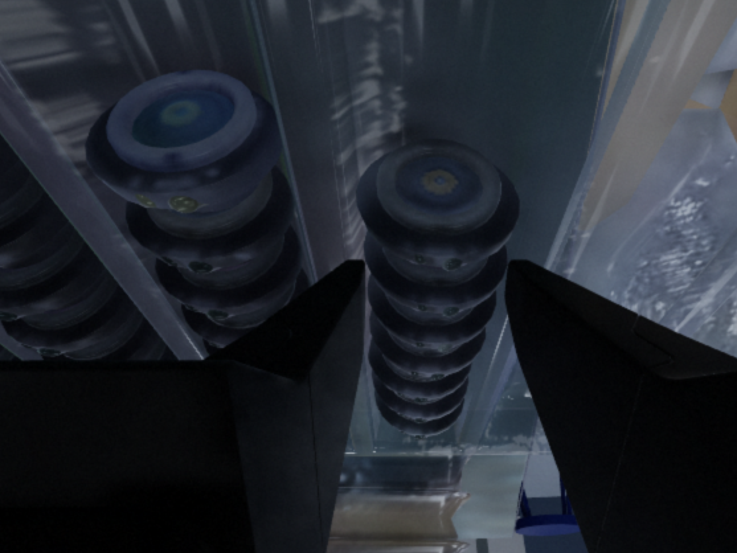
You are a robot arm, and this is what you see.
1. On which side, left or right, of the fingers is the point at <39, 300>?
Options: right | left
left
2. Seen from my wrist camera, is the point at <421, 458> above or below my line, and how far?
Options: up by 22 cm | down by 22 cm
down by 22 cm
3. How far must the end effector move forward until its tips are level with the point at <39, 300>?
1 cm.
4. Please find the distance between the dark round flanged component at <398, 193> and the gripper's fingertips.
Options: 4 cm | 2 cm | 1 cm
2 cm
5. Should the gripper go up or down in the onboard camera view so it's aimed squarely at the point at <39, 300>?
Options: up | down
down
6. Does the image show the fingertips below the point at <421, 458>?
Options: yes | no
no
